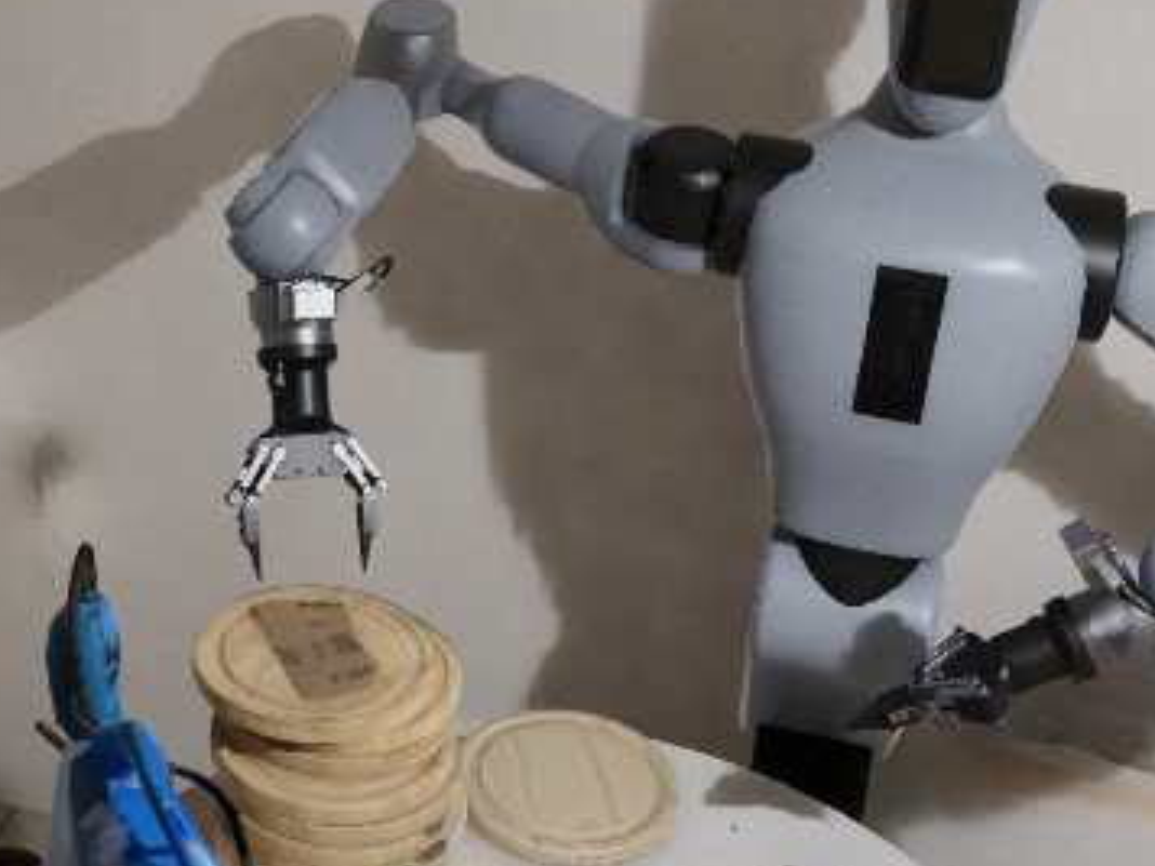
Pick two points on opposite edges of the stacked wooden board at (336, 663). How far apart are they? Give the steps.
True size ≈ 20.4 cm
Opposite edges: (192, 663), (437, 663)
Apparent size = 437 - 192 = 245 px
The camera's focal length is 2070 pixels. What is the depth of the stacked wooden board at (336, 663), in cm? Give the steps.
Distance = focal length · true size / apparent size = 2070 · 20.4 / 245 = 172.4 cm
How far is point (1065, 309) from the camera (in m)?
1.75
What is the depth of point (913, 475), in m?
1.83
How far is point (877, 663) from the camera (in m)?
1.93
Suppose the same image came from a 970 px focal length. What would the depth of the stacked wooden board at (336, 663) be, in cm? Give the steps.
Distance = focal length · true size / apparent size = 970 · 20.4 / 245 = 80.8 cm
